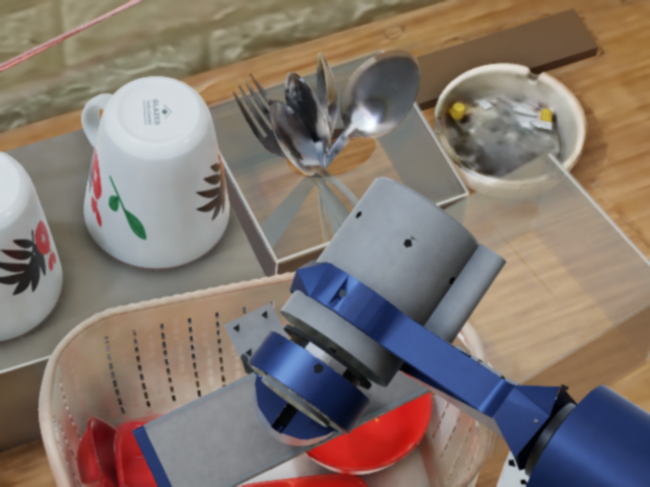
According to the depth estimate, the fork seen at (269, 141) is 47.3 in from the camera.
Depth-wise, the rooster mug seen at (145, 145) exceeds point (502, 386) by 11.2 in.
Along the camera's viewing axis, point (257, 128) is 47.1 in out.
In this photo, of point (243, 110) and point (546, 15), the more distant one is point (546, 15).
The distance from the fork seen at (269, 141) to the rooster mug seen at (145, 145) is 4.9 in.
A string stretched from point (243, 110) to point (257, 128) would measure 0.6 in.
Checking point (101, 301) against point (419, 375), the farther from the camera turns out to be point (101, 301).
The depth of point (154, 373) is 46.2 in.
